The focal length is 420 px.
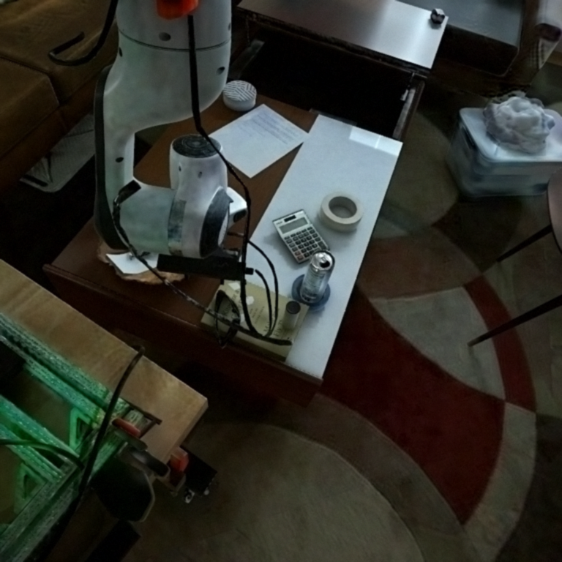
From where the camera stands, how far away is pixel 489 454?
4.181 feet

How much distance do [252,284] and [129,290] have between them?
0.959 feet

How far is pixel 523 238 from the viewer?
1760 mm

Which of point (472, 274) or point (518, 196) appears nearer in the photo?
point (472, 274)

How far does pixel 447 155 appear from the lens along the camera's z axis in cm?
194.6

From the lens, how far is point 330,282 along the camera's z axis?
105.9cm

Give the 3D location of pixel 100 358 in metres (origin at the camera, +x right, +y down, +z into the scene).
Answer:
(-0.254, 0.110, 0.587)

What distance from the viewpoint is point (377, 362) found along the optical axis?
1.393 m

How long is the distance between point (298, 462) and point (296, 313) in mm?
562

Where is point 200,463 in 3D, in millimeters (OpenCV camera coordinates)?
(-207, 468, 1071)

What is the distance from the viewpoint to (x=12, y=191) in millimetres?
1600

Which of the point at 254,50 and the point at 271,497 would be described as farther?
the point at 254,50

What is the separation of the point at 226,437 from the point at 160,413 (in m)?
0.717

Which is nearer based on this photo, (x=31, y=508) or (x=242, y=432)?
(x=31, y=508)

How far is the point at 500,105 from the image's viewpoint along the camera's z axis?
5.681 ft

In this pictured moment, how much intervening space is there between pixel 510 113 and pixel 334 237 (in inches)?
43.11

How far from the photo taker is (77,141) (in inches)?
68.66
